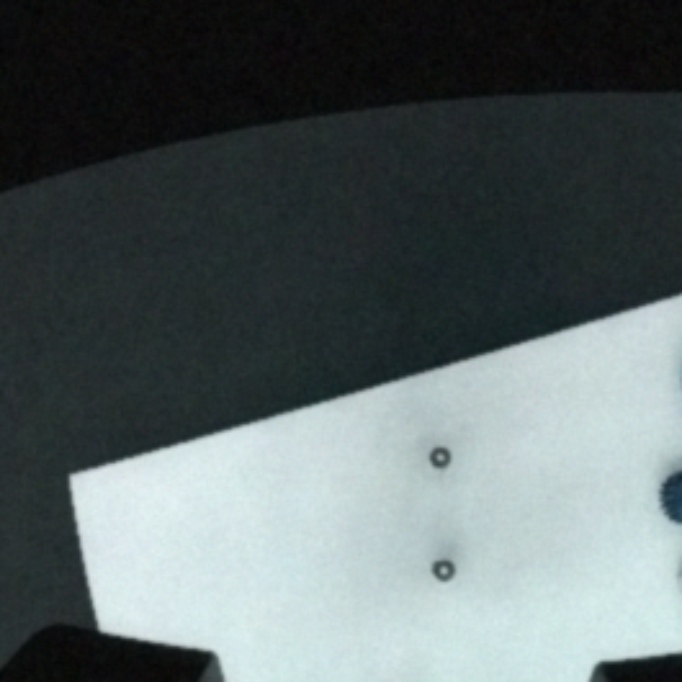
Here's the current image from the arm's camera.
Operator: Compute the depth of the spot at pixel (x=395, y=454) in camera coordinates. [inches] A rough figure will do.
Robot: Roughly 9 inches.
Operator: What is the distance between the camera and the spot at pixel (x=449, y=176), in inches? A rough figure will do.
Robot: Roughly 11 inches.
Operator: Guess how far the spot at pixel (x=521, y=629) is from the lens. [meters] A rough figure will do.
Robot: Roughly 0.19 meters.
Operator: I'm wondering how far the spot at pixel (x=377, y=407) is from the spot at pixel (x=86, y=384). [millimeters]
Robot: Roughly 137 millimeters.
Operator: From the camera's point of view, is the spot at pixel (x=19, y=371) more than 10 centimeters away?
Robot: Yes.
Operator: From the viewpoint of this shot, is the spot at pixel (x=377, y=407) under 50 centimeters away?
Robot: Yes.
